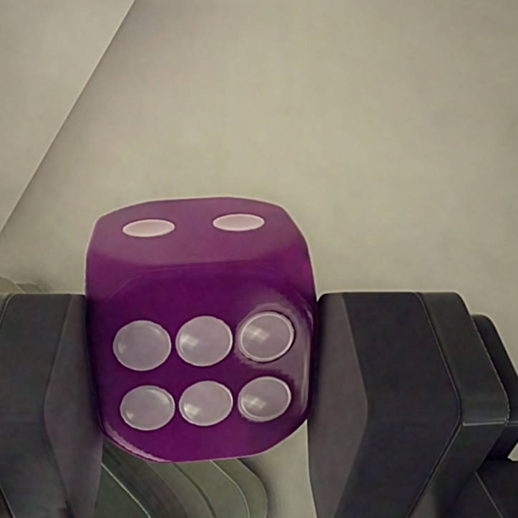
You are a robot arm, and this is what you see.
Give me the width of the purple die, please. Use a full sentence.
The true width of the purple die is 35 millimeters.
